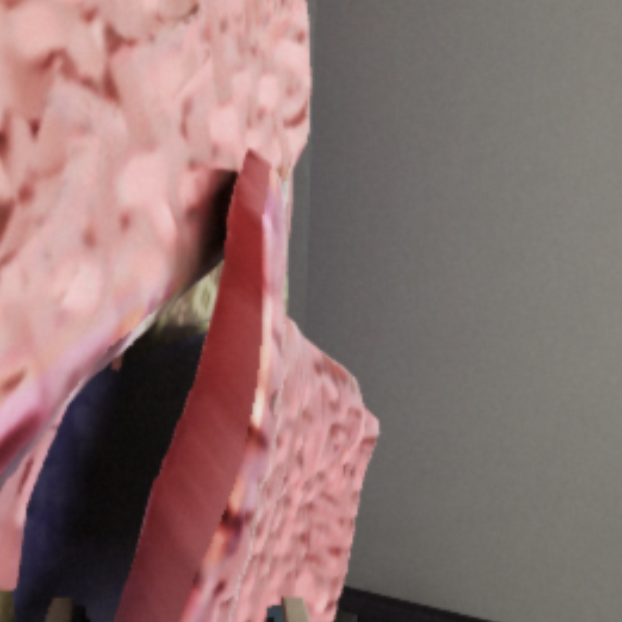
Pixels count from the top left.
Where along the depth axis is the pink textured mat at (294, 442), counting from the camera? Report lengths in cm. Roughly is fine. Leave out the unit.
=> 17
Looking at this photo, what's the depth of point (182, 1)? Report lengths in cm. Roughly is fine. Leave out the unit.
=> 10
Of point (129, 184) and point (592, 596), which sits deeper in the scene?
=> point (592, 596)
